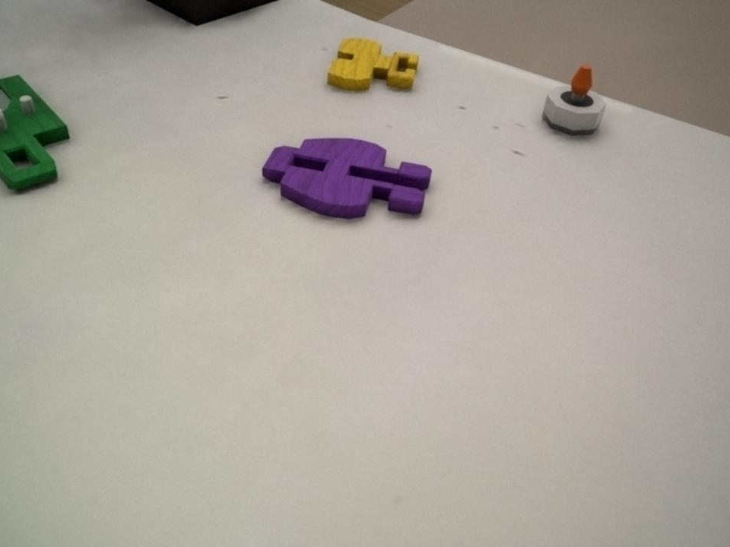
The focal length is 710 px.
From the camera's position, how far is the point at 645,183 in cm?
32.7

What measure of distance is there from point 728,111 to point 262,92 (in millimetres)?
261

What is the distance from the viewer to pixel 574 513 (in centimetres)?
19.8

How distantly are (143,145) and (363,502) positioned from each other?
7.91 inches

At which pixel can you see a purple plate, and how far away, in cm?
(328, 165), 30.7 cm

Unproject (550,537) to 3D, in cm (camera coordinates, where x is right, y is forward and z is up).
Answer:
(5.1, 19.3, -7.3)

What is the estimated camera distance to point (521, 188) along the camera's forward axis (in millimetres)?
317

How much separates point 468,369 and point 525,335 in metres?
0.03

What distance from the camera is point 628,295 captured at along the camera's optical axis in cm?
26.8

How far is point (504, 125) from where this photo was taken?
0.36m

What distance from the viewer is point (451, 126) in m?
0.35

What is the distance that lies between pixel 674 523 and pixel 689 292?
105mm

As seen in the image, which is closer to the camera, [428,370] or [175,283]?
[428,370]

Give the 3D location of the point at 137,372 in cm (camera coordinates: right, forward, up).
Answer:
(-7.2, 22.7, -3.1)

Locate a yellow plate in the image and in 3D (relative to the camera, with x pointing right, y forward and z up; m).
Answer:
(357, 52), at (-0.004, 0.392, 0.123)

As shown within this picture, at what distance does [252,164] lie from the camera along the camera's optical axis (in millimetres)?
317

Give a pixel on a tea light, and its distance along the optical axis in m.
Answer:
[588,107], 0.350 m

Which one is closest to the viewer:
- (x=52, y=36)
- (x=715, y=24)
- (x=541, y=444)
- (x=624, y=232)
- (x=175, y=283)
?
(x=541, y=444)

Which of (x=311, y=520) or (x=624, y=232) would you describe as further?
(x=624, y=232)

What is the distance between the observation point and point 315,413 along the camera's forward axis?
219 millimetres
